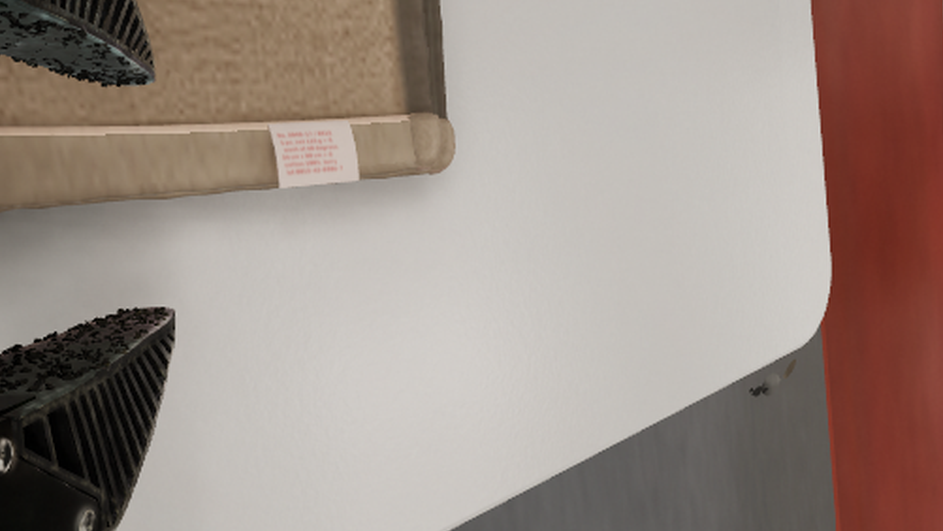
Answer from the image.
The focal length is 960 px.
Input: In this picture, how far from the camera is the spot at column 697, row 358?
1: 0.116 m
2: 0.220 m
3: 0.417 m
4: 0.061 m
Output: 3
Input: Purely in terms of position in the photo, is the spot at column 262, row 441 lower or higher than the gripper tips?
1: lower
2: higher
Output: 1
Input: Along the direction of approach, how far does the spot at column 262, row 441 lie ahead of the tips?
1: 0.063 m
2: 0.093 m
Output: 1
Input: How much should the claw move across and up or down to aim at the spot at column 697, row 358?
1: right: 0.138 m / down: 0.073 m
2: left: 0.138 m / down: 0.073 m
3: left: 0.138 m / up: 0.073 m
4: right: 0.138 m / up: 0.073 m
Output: 1
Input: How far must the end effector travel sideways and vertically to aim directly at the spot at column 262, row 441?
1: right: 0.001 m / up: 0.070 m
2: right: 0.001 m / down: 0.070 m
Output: 2
